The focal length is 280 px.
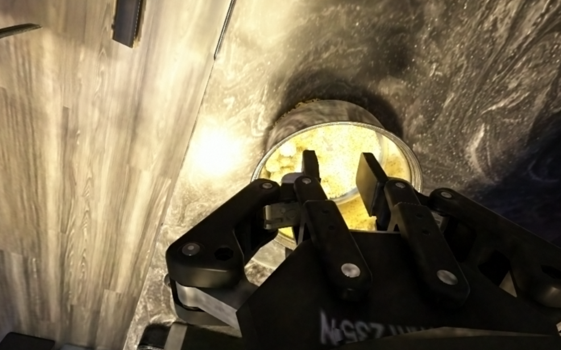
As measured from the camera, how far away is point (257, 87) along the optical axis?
323 mm

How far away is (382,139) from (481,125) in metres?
0.125

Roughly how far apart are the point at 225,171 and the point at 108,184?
140.2 centimetres

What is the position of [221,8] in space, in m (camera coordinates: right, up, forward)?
(-0.219, 0.619, 1.029)

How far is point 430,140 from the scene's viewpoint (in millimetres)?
359

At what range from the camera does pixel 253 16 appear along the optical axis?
0.283 meters

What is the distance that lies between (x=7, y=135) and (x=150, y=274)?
4.609 ft

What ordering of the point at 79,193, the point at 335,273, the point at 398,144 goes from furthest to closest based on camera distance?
the point at 79,193 → the point at 398,144 → the point at 335,273

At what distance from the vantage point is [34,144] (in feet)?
4.501

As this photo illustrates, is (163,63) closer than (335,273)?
No

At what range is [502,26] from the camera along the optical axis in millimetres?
285

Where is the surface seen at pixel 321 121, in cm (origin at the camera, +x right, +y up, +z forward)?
(3.9, 5.0, 25.9)

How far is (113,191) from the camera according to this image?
1531 millimetres

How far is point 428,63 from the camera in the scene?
0.306 meters

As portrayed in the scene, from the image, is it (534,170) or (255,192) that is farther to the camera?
(534,170)

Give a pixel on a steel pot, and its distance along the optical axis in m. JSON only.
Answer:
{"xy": [335, 114], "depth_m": 0.271}

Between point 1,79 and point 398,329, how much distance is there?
1.723m

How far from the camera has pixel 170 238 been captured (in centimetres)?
47.1
